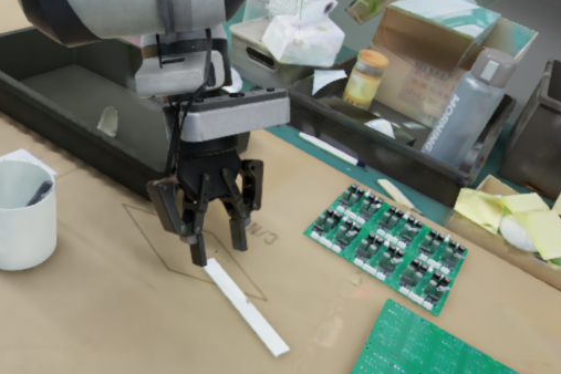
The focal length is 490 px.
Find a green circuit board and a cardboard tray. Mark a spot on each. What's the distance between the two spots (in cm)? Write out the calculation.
Green circuit board: at (377, 242), depth ≈ 68.5 cm
Cardboard tray: at (513, 241), depth ≈ 74.2 cm
Difference across the image ≈ 22.1 cm
Depth difference = 74.2 - 68.5 = 5.7 cm
Total distance = sqrt(difference across the image^2 + depth difference^2) = sqrt(22.1^2 + 5.7^2) = 22.8 cm
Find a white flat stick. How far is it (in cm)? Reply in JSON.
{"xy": [248, 307], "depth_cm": 55.8}
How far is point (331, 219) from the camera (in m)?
0.689
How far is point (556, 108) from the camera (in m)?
0.867
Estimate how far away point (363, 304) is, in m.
0.613
